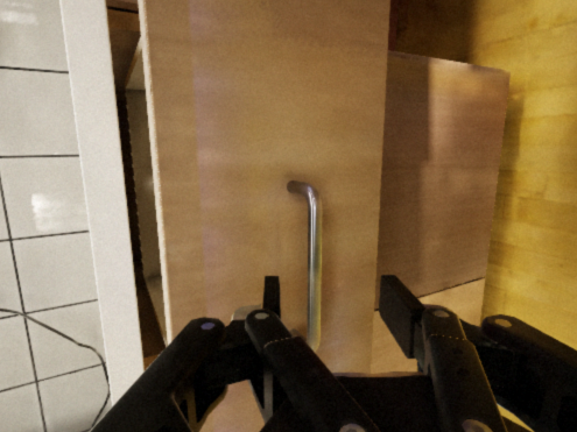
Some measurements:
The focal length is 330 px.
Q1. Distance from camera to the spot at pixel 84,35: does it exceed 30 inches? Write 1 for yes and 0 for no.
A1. 0

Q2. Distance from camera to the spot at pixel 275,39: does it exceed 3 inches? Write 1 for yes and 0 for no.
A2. 1

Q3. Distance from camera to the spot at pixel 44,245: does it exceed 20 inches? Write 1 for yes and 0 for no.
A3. 1

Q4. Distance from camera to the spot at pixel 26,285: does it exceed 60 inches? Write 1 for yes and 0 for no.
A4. 0

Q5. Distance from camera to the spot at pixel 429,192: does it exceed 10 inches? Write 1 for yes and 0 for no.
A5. 1

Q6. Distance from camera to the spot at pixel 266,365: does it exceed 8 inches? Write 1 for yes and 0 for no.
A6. 0

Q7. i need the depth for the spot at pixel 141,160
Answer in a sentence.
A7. The distance between the lens and the spot at pixel 141,160 is 23.7 inches.

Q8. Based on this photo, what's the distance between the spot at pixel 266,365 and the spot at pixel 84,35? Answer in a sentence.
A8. Between the spot at pixel 266,365 and the spot at pixel 84,35, the distance is 13.8 inches.

